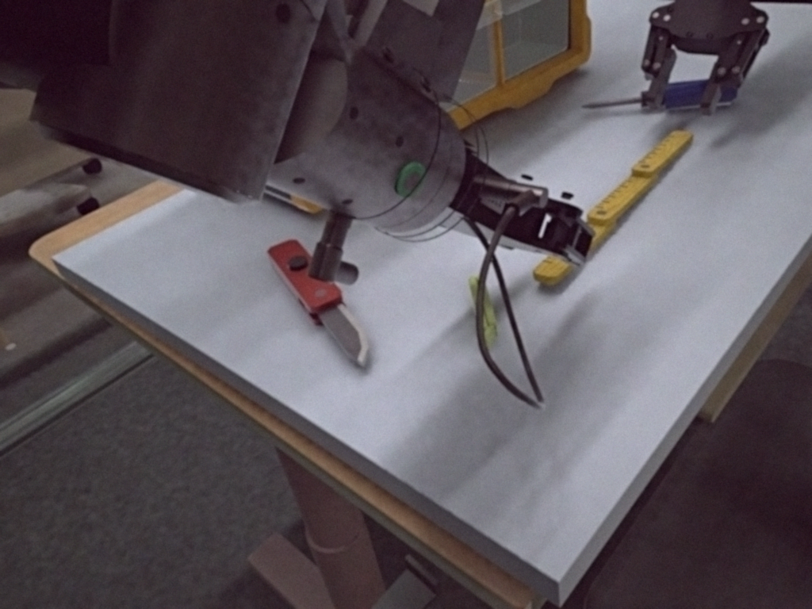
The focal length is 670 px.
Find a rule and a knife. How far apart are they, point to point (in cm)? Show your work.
Rule: pixel (629, 195), depth ≈ 47.8 cm
Knife: pixel (331, 315), depth ≈ 41.7 cm
Gap across the image ≈ 22.4 cm
Depth gap = 47.8 − 41.7 = 6.1 cm
Total distance = √(gap across the image² + depth gap²) = √(22.4² + 6.1²) = 23.2 cm
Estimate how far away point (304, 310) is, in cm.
43.7
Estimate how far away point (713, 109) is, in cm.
52.3
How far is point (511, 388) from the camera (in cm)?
25.3
